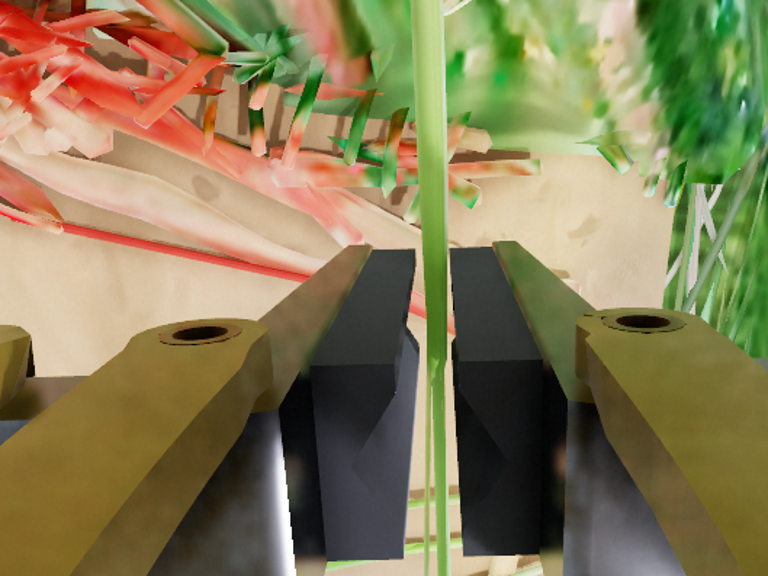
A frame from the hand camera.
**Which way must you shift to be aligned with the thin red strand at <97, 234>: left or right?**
left

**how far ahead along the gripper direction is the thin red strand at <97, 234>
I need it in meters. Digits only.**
0.14

